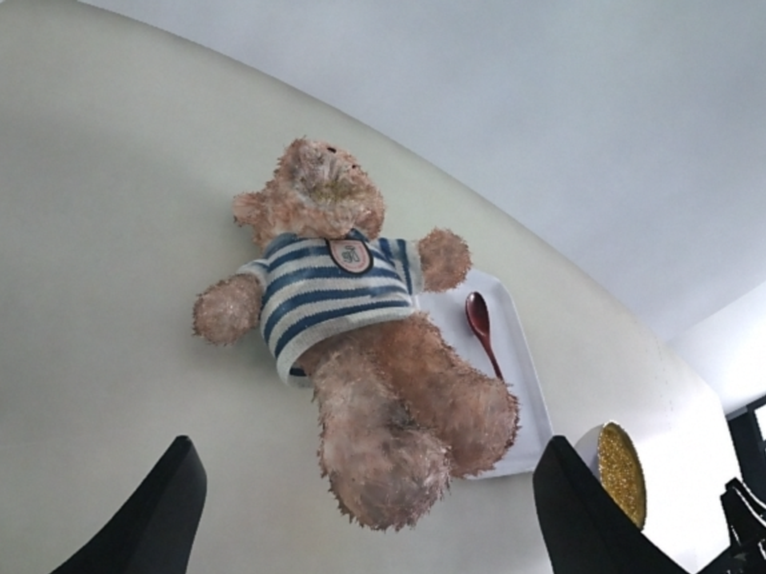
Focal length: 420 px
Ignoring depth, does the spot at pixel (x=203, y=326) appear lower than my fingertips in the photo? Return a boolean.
False.

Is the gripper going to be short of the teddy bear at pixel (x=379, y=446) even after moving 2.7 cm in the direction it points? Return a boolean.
True

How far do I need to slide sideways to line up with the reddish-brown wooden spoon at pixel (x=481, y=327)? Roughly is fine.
Right 14 cm.

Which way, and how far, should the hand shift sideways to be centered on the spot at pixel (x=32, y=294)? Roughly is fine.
Left 22 cm.

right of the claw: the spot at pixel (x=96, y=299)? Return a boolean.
False

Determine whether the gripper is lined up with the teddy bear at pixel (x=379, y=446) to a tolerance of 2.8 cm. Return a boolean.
False

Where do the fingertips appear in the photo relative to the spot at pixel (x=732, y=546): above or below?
Above.

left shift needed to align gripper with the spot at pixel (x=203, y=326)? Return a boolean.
True

